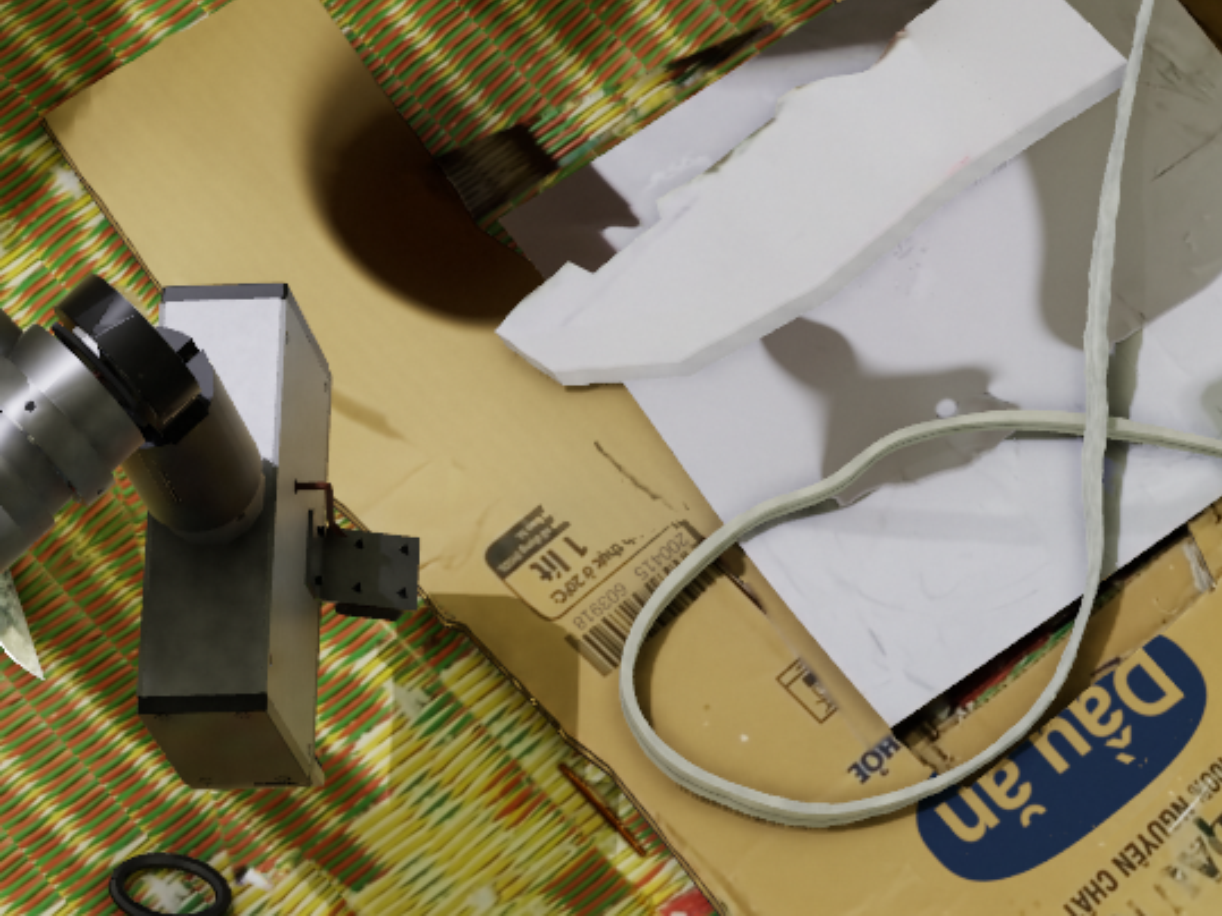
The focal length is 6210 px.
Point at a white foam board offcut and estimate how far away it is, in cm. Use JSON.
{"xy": [665, 291], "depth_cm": 234.9}
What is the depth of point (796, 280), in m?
2.353
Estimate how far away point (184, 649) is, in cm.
205.5
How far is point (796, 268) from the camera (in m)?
2.355
